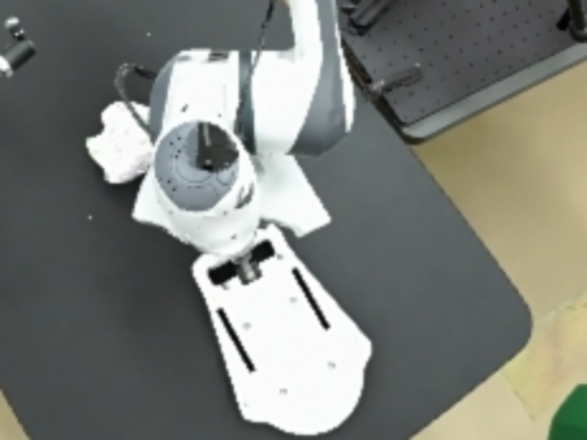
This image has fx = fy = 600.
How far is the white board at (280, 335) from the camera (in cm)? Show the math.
Real size ≈ 16.4 cm
Edges: (226, 360), (340, 308)
Size in the image = √((340 − 226)² + (360 − 308)²) = 125 px
Depth = focal length × real size ÷ size in the image = 600 × 16.4 ÷ 125 = 78.7 cm
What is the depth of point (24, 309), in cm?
81.6
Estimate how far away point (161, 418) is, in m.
0.79
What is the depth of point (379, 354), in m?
0.80
